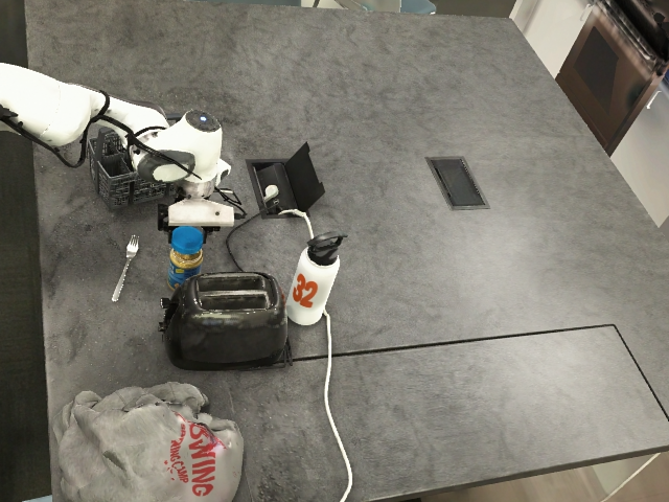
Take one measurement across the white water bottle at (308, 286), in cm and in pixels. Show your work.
Physical span ≈ 8.8 cm
Opposite edges: (292, 281), (329, 293)
Span in pixels = sqrt((329 - 292)^2 + (293 - 281)^2) = 39 px
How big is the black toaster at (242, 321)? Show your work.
Physical span ≈ 27.1 cm
Opposite edges: (163, 321), (287, 321)
Span in pixels = 287 - 163 = 124 px
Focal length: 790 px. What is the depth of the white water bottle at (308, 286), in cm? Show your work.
Distance from the camera = focal length * physical span / span in pixels = 790 * 8.8 / 39 = 178.3 cm
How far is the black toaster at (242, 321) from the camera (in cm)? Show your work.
Distance from the camera = focal length * physical span / span in pixels = 790 * 27.1 / 124 = 172.7 cm
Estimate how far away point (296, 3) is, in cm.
305.0
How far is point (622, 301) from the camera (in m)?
2.213
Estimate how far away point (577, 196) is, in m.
2.480
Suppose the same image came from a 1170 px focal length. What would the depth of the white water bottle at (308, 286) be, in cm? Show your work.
Distance from the camera = focal length * physical span / span in pixels = 1170 * 8.8 / 39 = 264.0 cm
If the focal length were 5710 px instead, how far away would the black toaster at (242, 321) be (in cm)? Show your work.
Distance from the camera = focal length * physical span / span in pixels = 5710 * 27.1 / 124 = 1247.9 cm
